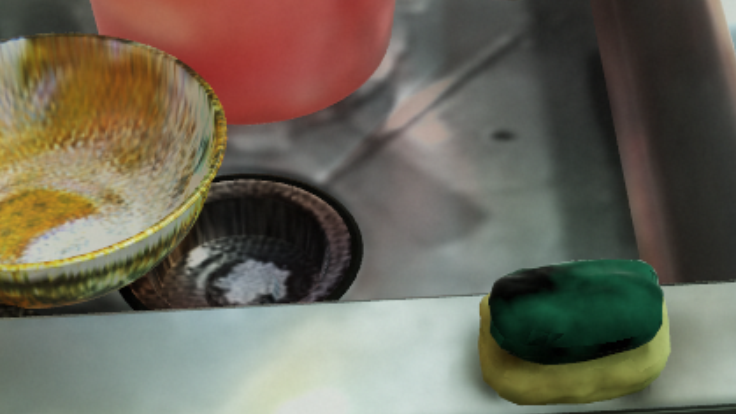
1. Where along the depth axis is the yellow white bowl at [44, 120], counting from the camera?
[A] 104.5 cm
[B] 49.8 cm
[A] 104.5 cm
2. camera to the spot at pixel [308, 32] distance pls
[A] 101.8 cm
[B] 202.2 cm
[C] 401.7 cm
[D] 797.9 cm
[A] 101.8 cm
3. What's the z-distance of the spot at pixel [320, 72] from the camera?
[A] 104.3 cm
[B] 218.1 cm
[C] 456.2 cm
[A] 104.3 cm
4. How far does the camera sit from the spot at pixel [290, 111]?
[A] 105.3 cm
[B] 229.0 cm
[A] 105.3 cm
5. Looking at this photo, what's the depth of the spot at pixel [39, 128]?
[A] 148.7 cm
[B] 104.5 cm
[B] 104.5 cm
